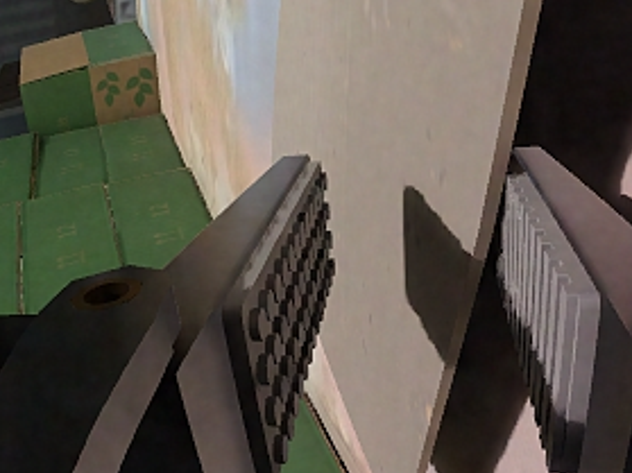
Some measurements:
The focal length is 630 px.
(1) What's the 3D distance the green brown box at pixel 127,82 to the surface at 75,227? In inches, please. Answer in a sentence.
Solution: They're about 12.5 inches apart.
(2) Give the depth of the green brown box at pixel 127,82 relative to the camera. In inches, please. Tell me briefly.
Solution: Approximately 31.6 inches.
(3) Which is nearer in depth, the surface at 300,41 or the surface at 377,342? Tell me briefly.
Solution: The surface at 377,342, I think.
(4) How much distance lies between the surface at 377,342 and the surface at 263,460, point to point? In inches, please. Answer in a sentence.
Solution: I get 3.8 inches.
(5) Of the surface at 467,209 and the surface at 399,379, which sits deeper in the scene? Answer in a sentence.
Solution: I think the surface at 399,379.
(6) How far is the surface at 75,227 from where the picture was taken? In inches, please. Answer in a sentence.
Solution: It's 21.8 inches away.
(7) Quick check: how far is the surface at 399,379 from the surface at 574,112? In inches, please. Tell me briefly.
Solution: Somewhere around 2.8 inches.
